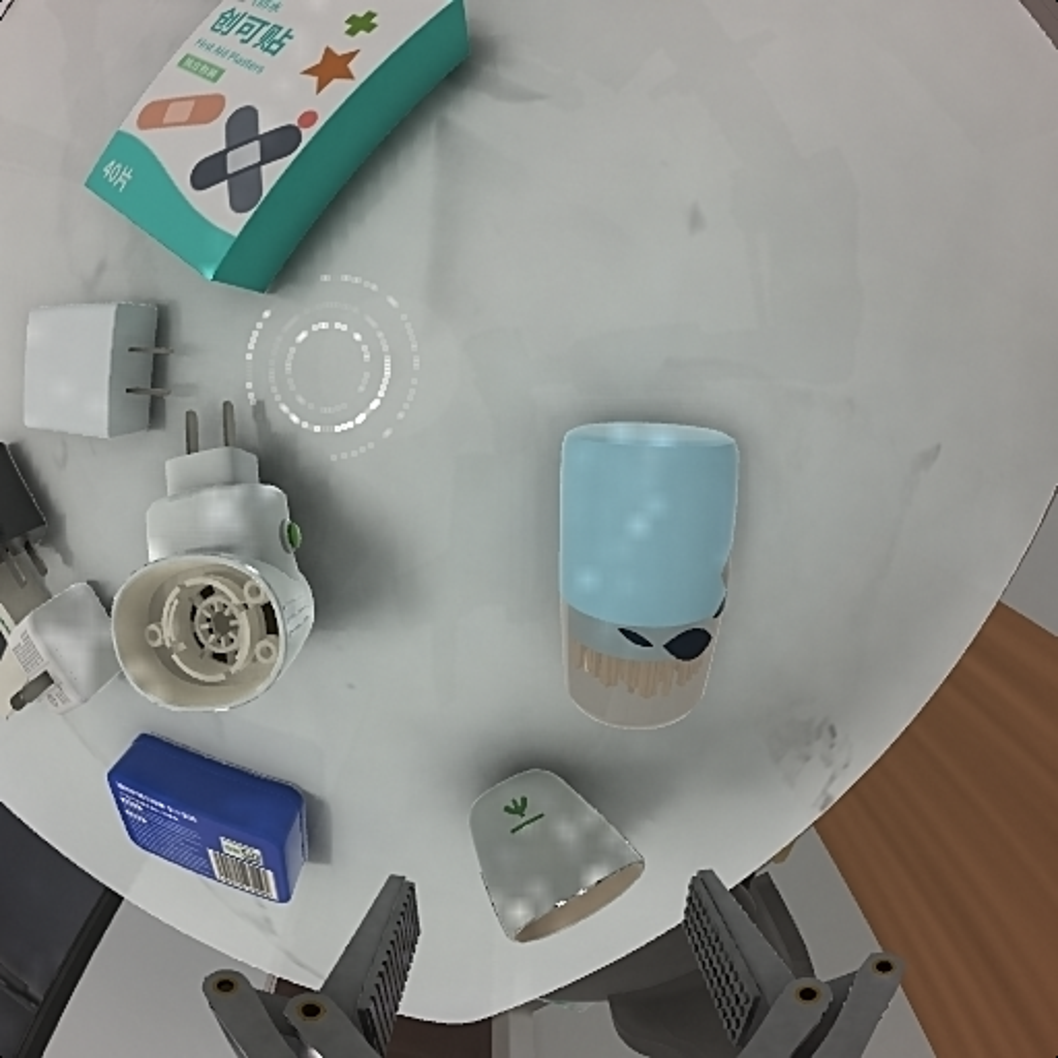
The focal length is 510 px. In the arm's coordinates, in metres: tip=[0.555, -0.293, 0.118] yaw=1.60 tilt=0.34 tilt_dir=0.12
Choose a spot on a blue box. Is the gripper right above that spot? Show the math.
Blue box: at (228, 817)
Spot straight below the gripper: (547, 834)
Gap right in the image ≈ -0.123 m
Gap up in the image ≈ -0.002 m
Image right, in the arm's axes = (cos(yaw), sin(yaw)) = (cos(1.60), sin(1.60)) = (-0.029, 1.000)
Image up, in the arm's axes = (-sin(yaw), cos(yaw)) = (-1.000, -0.029)
Move = gap right × image right + gap up × image up = -0.123 × (-0.029, 1.000) + (-0.002) × (-1.000, -0.029) = (0.006, -0.123) m
Target = tip + move = (0.555, -0.293) + (0.006, -0.123) = (0.561, -0.416) m
Distance to move = √(0.006² + (-0.123)²) = 0.123 m
Lined up (within 0.02 m)? 0.123 ≥ 0.02, so no
